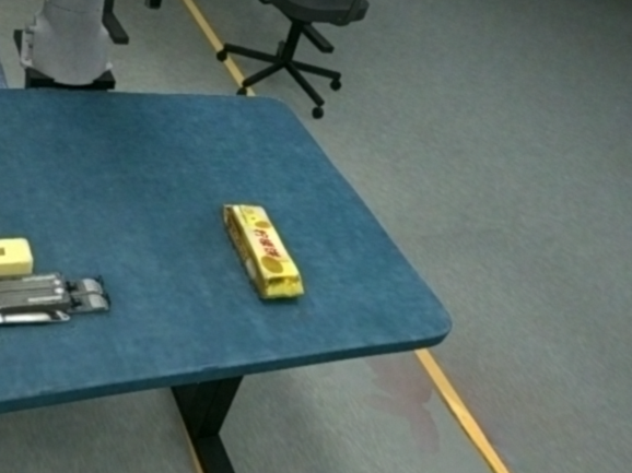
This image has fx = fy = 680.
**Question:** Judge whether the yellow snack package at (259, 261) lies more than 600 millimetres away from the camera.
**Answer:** yes

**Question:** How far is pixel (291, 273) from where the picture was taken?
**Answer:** Its depth is about 1022 millimetres.

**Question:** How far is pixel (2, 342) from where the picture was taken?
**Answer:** Roughly 796 millimetres from the viewpoint.

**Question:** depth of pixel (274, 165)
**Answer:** It's about 1333 millimetres away.

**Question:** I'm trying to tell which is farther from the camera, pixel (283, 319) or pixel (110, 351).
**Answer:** Pixel (283, 319), by depth.

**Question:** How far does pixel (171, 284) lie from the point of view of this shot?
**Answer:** Close to 981 millimetres.

